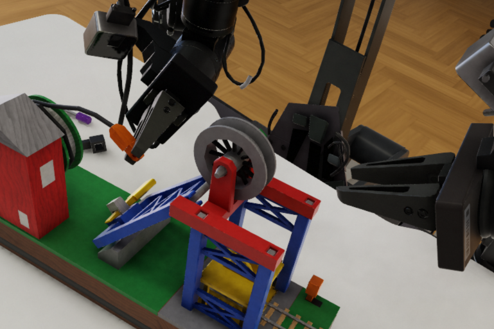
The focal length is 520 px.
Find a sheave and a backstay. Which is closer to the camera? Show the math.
Sheave: pixel (264, 171), depth ≈ 40.3 cm
Backstay: pixel (151, 208), depth ≈ 52.8 cm
Comparison: 40.3 < 52.8
Answer: sheave
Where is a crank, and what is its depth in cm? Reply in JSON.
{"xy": [86, 143], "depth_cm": 71.3}
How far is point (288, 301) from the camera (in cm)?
53.2
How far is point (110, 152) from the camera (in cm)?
73.0
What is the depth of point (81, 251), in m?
0.529
